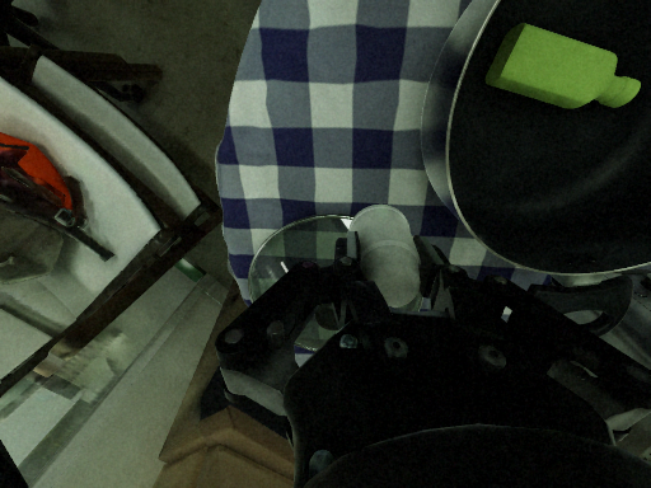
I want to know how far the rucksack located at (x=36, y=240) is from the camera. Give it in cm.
50.5
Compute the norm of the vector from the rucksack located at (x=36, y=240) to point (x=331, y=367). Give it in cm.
72.1
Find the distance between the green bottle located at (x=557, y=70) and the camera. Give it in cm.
20.5
